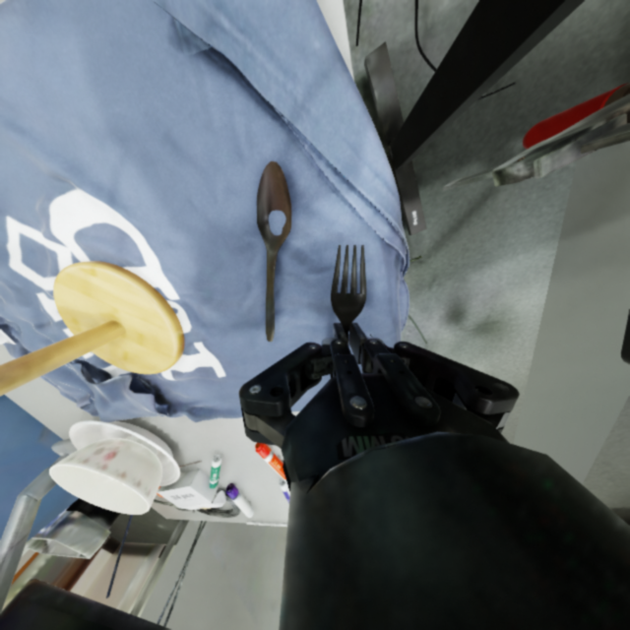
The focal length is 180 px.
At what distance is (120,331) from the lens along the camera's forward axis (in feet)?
0.762

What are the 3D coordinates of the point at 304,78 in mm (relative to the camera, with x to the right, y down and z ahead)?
(-7, -159, 123)

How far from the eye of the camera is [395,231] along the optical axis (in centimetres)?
16.8

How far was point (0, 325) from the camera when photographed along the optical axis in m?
0.276

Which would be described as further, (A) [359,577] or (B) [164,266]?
(B) [164,266]

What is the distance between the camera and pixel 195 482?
1.301ft

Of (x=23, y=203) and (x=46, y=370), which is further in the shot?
(x=23, y=203)

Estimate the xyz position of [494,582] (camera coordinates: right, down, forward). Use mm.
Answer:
(22, 32, 22)

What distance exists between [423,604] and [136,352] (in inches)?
13.82

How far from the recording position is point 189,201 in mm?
175

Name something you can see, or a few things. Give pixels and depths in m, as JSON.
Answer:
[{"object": "white bowl", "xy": [129, 459], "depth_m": 0.322}, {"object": "dark plastic spoon", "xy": [274, 195], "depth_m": 0.162}, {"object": "white box", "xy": [185, 494], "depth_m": 0.406}, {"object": "black plastic fork", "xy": [350, 302], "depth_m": 0.146}, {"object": "wooden stand", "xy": [137, 317], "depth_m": 0.227}]

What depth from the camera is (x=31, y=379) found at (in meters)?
0.166

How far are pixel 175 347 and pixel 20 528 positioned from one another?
55.9 centimetres

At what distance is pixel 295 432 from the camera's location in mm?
66

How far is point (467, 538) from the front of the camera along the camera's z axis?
0.025 metres

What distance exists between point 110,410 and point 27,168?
33.8 centimetres

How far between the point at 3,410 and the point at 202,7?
1.122 m

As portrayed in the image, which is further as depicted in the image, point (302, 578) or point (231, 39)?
point (231, 39)
